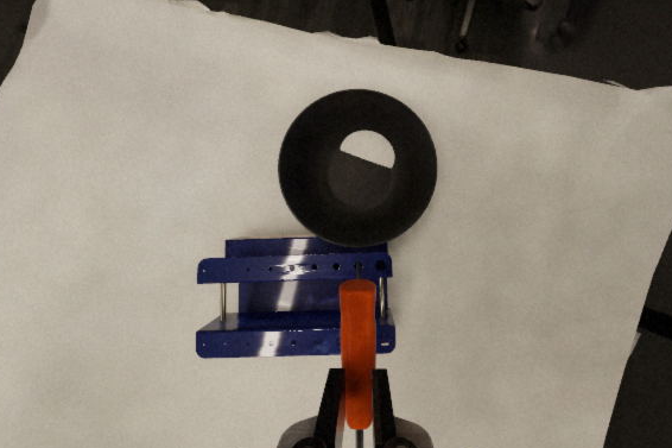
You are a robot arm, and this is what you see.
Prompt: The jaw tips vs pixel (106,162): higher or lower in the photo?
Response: lower

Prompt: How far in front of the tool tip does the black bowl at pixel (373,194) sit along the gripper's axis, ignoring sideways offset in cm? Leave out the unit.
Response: 19.9

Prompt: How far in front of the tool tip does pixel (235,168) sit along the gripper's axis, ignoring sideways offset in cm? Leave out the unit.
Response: 20.5

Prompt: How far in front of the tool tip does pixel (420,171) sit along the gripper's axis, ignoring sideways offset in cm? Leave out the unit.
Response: 17.0

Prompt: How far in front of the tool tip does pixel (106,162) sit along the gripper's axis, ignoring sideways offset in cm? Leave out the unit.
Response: 20.6

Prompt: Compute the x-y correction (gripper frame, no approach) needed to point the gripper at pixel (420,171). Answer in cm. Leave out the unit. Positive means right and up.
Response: [+7.1, +12.8]

